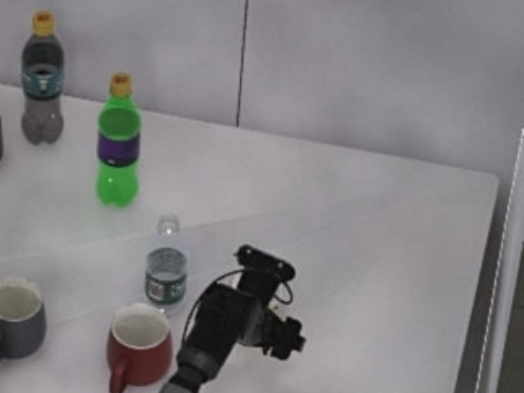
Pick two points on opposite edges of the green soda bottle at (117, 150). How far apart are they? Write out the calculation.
True size: about 6.1 cm
Endpoints: (96, 150), (140, 152)
Apparent size = sqrt((140 - 96)^2 + (152 - 150)^2) = 44 px
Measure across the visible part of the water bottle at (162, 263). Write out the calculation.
True size: about 5.8 cm
Endpoints: (145, 262), (187, 265)
Apparent size = sqrt((187 - 145)^2 + (265 - 262)^2) = 42 px
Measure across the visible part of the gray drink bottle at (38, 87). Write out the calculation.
True size: about 6.0 cm
Endpoints: (21, 87), (63, 88)
Apparent size = sqrt((63 - 21)^2 + (88 - 87)^2) = 42 px
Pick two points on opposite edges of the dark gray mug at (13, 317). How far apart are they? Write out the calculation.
True size: about 11.5 cm
Endpoints: (13, 277), (13, 360)
Apparent size = 360 - 277 = 83 px
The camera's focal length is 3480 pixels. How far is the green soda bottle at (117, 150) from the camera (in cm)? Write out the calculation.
Distance from the camera = focal length * true size / apparent size = 3480 * 6.1 / 44 = 482.5 cm
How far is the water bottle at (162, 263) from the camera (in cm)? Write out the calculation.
Distance from the camera = focal length * true size / apparent size = 3480 * 5.8 / 42 = 480.6 cm
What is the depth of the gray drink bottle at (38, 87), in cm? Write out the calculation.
Distance from the camera = focal length * true size / apparent size = 3480 * 6.0 / 42 = 497.1 cm
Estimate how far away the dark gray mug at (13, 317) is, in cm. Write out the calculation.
Distance from the camera = focal length * true size / apparent size = 3480 * 11.5 / 83 = 482.2 cm
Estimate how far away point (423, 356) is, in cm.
480.0
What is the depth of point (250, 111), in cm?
502.8
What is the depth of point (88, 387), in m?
4.769
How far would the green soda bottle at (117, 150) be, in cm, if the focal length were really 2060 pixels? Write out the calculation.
Distance from the camera = focal length * true size / apparent size = 2060 * 6.1 / 44 = 285.6 cm
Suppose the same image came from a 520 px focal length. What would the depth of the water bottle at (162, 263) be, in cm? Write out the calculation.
Distance from the camera = focal length * true size / apparent size = 520 * 5.8 / 42 = 71.8 cm
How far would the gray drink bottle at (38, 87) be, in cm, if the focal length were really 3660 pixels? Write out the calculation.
Distance from the camera = focal length * true size / apparent size = 3660 * 6.0 / 42 = 522.9 cm
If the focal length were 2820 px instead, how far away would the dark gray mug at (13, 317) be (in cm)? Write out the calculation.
Distance from the camera = focal length * true size / apparent size = 2820 * 11.5 / 83 = 390.7 cm
